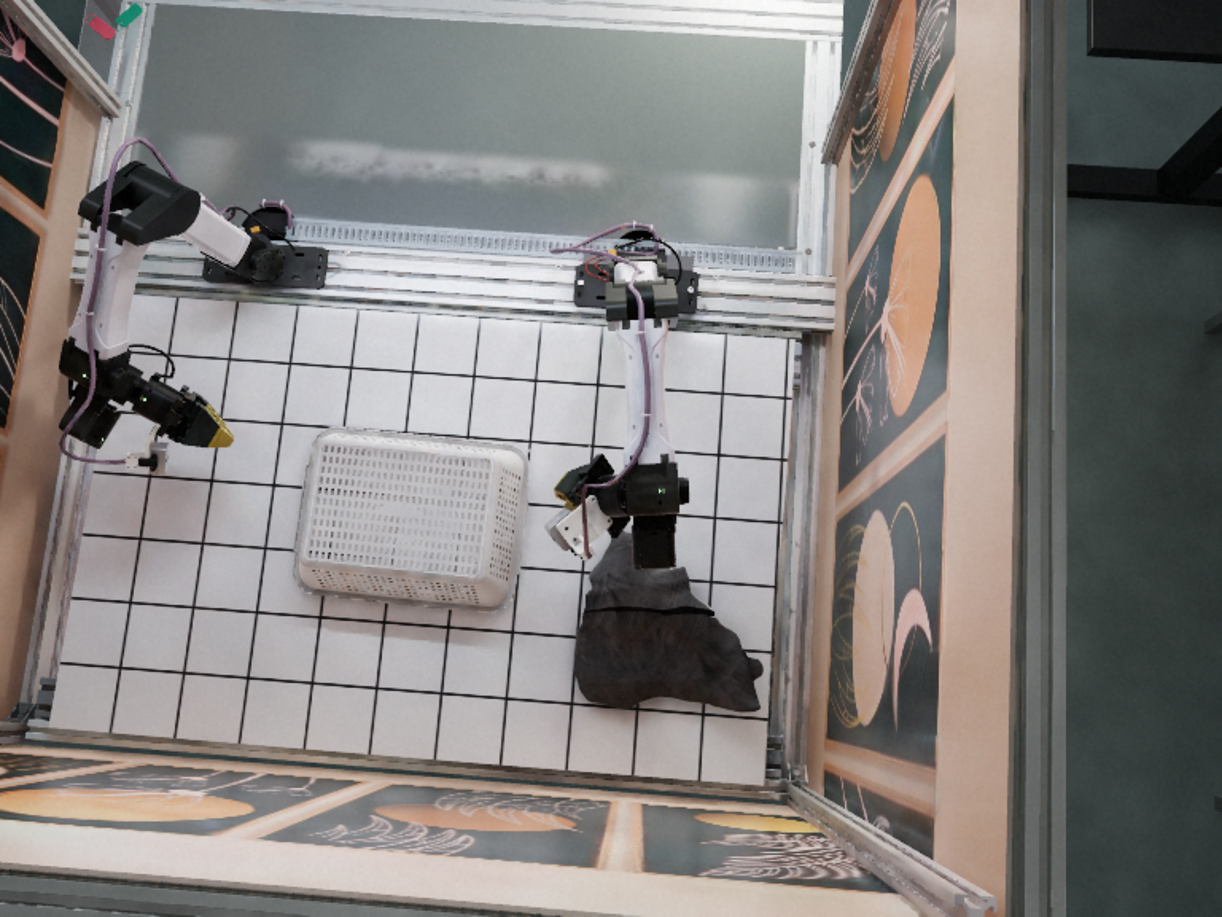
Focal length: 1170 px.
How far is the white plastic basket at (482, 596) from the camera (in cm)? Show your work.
True size: about 35.8 cm
Edge pixels: (299, 508), (525, 531)
Apparent size = sqrt((525 - 299)^2 + (531 - 508)^2) = 227 px
Distance = focal length * true size / apparent size = 1170 * 35.8 / 227 = 184.5 cm
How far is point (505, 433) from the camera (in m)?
1.863
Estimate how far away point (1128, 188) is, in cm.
270.8
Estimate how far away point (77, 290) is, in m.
1.960
